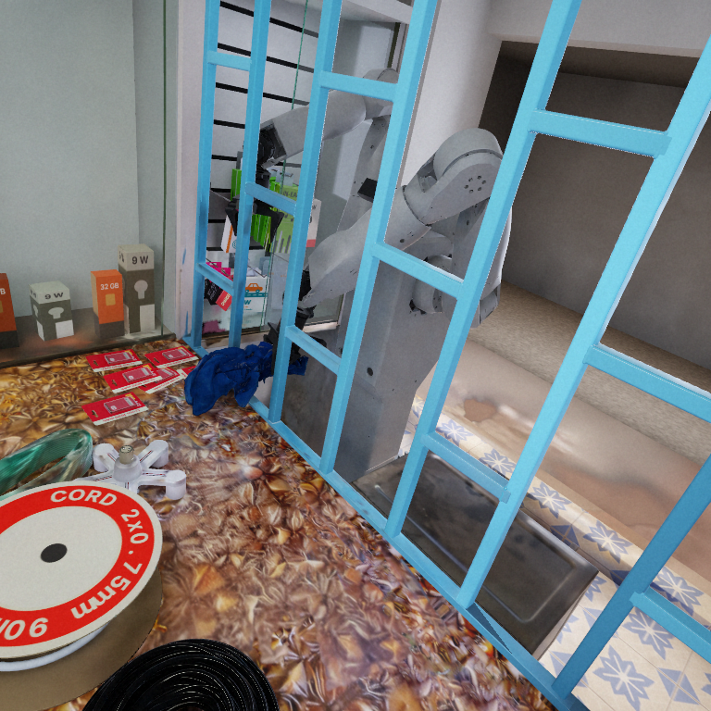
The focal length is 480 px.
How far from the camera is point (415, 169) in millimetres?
2414

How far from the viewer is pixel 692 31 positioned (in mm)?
1740

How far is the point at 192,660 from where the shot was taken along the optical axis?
0.59 metres

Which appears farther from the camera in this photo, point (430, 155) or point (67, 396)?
point (430, 155)

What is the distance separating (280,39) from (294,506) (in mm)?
1340

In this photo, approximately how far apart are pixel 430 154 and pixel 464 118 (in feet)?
0.91

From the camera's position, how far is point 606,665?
6.538ft

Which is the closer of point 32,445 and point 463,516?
point 32,445

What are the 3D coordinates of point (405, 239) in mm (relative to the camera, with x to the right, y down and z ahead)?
(95, -222, 920)

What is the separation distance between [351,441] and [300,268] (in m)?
0.79

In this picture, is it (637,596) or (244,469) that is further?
(244,469)

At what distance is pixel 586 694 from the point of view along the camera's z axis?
6.136ft

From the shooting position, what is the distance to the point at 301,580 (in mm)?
765

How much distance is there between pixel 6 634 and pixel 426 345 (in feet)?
3.71

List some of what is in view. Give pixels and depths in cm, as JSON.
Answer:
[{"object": "white star-shaped plug adapter", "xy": [121, 465], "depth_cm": 81.2}, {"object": "red battery pack", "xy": [125, 379], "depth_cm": 113.0}, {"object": "blue cloth", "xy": [224, 376], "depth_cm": 104.3}]

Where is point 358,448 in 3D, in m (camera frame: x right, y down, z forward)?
(0.010, 0.300, 1.552)

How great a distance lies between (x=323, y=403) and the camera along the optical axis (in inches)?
78.71

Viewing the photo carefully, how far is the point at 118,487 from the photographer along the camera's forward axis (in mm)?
726
